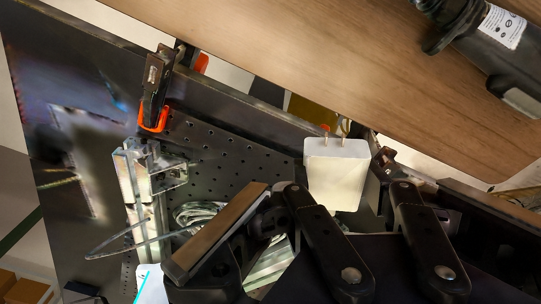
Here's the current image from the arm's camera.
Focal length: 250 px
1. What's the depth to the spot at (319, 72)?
268 mm
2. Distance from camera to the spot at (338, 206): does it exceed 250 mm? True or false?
False
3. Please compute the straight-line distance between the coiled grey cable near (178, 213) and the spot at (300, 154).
208 mm
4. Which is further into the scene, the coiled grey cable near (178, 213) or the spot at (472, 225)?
The coiled grey cable near (178, 213)
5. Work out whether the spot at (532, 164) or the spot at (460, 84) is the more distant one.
The spot at (532, 164)
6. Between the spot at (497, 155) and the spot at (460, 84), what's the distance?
119 mm
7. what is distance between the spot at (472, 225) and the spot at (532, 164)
1491 mm
